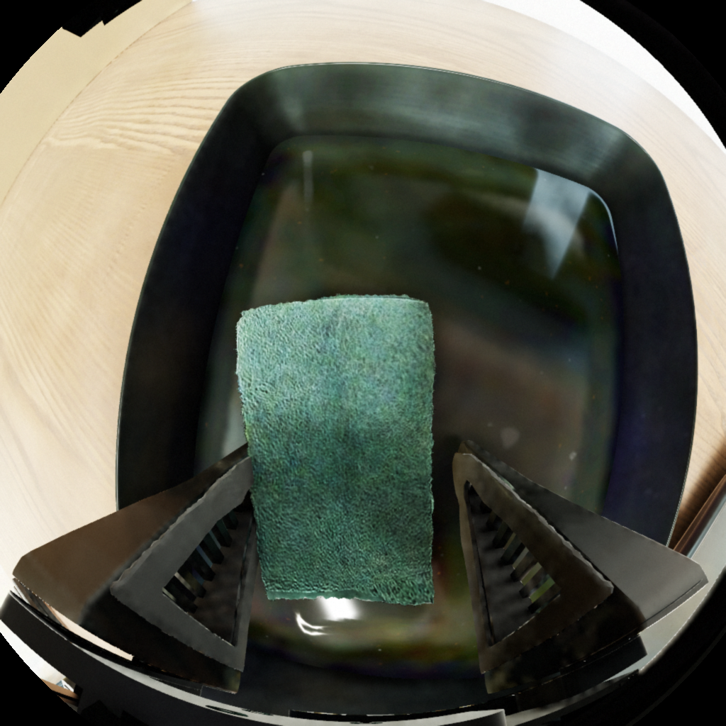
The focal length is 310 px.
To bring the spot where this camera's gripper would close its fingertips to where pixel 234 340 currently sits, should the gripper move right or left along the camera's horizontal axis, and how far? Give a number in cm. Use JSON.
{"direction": "left", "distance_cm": 4.8}

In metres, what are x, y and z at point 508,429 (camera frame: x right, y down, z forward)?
(0.052, 0.024, 0.101)

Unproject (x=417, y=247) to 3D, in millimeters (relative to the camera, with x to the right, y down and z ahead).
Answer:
(21, -44, 110)

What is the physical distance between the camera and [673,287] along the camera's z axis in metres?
0.07

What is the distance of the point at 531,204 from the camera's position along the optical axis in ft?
0.36

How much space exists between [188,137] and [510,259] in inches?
7.72

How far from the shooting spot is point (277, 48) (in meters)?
0.14

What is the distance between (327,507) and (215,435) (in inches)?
2.19

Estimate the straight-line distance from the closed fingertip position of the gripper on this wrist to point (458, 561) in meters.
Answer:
0.06

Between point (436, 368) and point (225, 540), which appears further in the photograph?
point (436, 368)

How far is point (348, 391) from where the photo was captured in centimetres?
8.2

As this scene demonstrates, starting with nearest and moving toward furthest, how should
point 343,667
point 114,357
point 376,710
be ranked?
point 376,710 → point 343,667 → point 114,357

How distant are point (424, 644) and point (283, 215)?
7.53 inches

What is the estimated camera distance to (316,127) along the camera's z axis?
11.5cm

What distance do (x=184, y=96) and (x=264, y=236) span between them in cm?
17.8

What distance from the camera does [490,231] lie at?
109 millimetres

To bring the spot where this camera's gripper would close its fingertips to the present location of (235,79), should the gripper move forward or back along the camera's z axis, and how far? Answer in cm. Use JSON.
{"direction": "forward", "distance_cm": 4.6}

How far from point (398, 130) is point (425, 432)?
12.7 centimetres

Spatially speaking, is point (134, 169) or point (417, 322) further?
point (134, 169)

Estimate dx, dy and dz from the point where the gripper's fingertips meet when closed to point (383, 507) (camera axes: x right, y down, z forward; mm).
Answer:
(6, 10, -16)

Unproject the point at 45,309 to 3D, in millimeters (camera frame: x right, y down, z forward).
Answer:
(-218, -37, 132)

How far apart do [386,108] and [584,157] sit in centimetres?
9.2

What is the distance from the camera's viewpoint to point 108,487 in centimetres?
11.5

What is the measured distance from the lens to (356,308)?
85 mm

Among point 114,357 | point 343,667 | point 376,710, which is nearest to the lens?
point 376,710

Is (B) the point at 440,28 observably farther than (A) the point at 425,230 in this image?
Yes

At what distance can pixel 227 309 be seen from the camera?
11.3 cm
